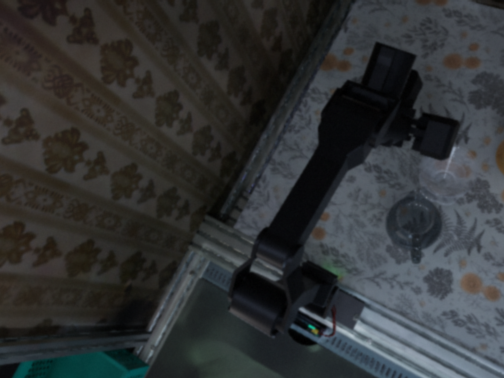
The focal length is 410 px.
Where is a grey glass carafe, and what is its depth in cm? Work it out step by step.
Position in the image: (424, 223)
Edge pixels: (394, 204), (433, 243)
Size in the image = √((433 − 394)² + (243 − 204)²) = 55 px
True size ≈ 10.8 cm
Depth = focal length × true size ÷ size in the image = 410 × 10.8 ÷ 55 = 80.5 cm
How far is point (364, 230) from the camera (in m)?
0.873
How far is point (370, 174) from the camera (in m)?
0.897
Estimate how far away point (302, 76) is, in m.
1.040
